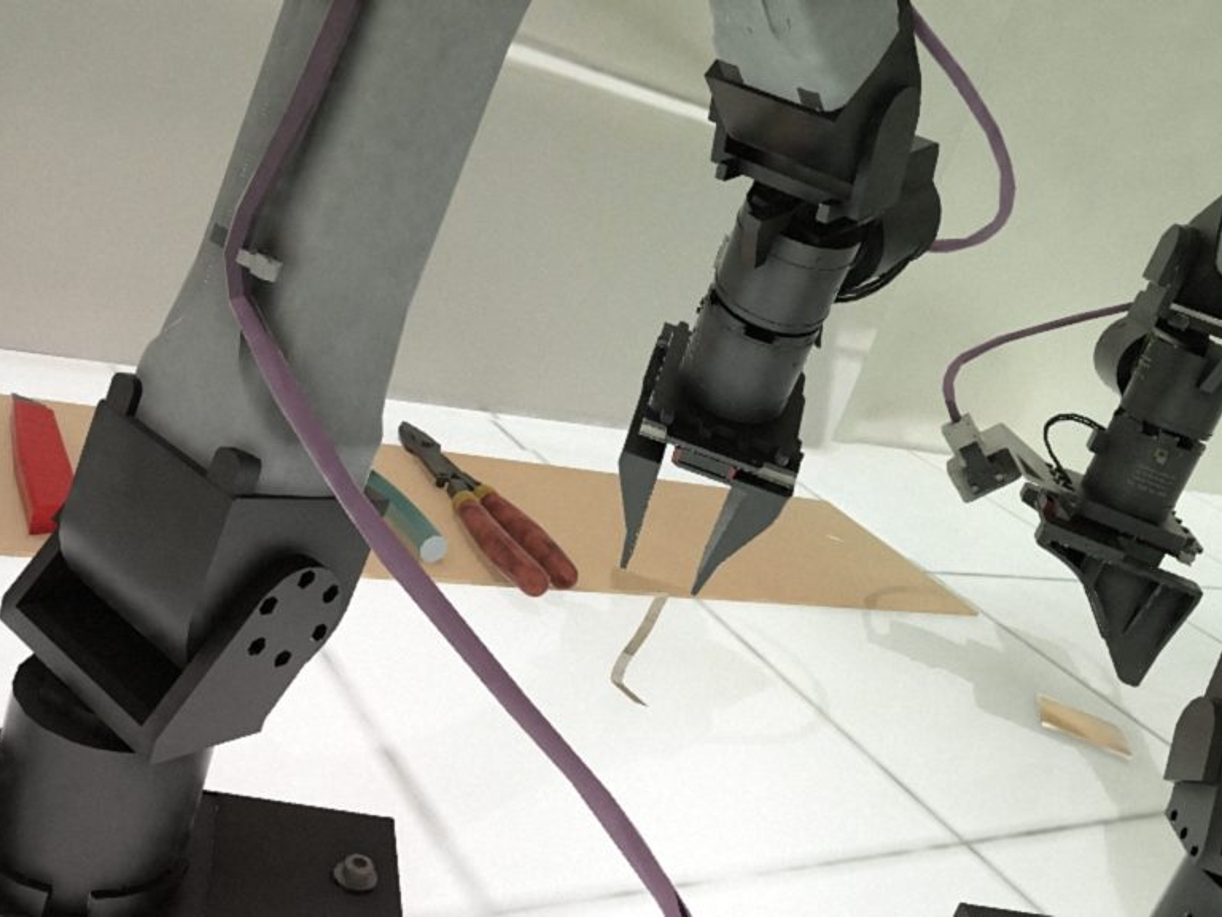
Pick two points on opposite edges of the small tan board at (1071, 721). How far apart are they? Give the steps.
Physical size: about 6.3 cm
Endpoints: (1039, 708), (1129, 746)
Size in pixels = sqrt((1129 - 1039)^2 + (746 - 708)^2) = 98 px
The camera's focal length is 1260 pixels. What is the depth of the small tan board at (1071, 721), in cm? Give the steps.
Distance from the camera = focal length * physical size / size in pixels = 1260 * 6.3 / 98 = 81.0 cm
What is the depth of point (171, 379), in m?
0.362
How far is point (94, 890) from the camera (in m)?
0.376
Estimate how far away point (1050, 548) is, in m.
0.771
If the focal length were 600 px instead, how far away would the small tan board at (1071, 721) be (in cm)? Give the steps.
Distance from the camera = focal length * physical size / size in pixels = 600 * 6.3 / 98 = 38.6 cm
